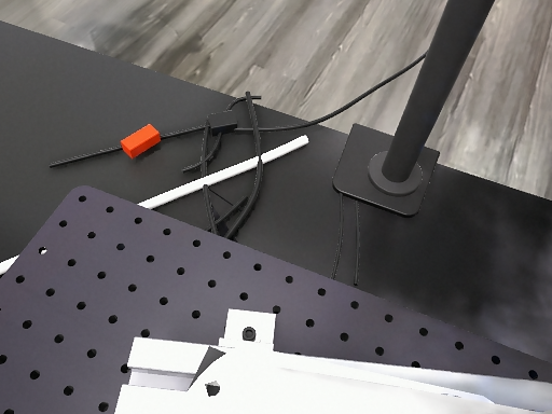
**What's farther from the viewpoint: pixel (x=193, y=180) or pixel (x=451, y=132)?**
pixel (x=451, y=132)

**Would you say pixel (x=162, y=380) or pixel (x=371, y=188) is farther from the camera?**
pixel (x=371, y=188)

**quick check: pixel (x=106, y=321) or pixel (x=256, y=216) closer to cam?**
pixel (x=106, y=321)

**the depth at pixel (x=248, y=320)? Round it. Don't use digits.**
thirty-three centimetres

**How far would I have to move to get from pixel (x=256, y=216) to pixel (x=193, y=180) in a straight line? Round it. Don't use digits.**
six centimetres

**Find the distance between pixel (x=248, y=320) and pixel (x=106, y=321). Round it. Don't use digits.**
ten centimetres

